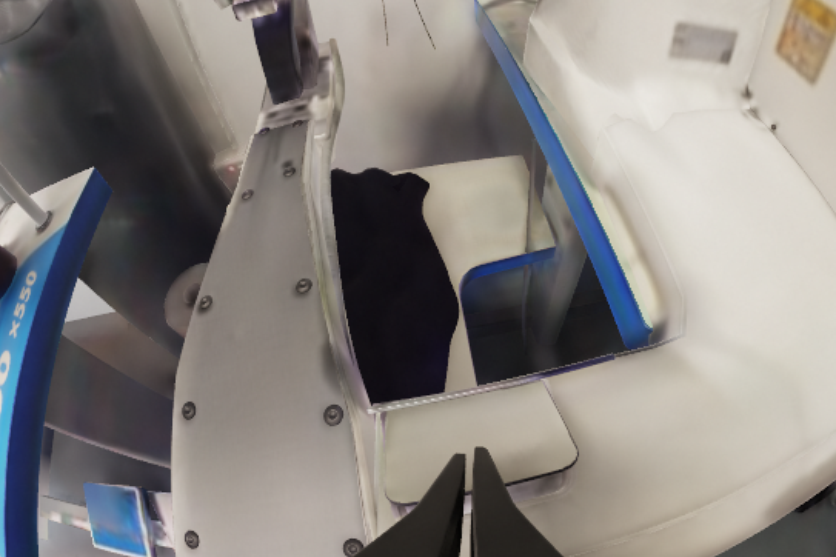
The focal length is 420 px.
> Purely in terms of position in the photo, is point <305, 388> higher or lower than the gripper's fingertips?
In the photo, point <305, 388> appears higher than the gripper's fingertips.
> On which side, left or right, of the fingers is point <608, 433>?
Hmm, right.
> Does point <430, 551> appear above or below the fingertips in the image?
Point <430, 551> appears below the fingertips in the image.
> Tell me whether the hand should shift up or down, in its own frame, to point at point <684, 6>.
Shift up.
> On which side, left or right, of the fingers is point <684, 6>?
Hmm, right.
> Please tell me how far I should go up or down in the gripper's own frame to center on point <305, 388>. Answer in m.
It's 0.011 m down in the gripper's frame.
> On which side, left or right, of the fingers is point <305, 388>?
Hmm, left.
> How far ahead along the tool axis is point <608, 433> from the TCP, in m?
About 0.046 m, forward only.
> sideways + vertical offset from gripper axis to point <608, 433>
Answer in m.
Go 0.054 m right and 0.027 m down.
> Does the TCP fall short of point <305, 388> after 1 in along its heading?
Yep.
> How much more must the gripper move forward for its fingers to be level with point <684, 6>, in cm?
Something like 18.1 cm.
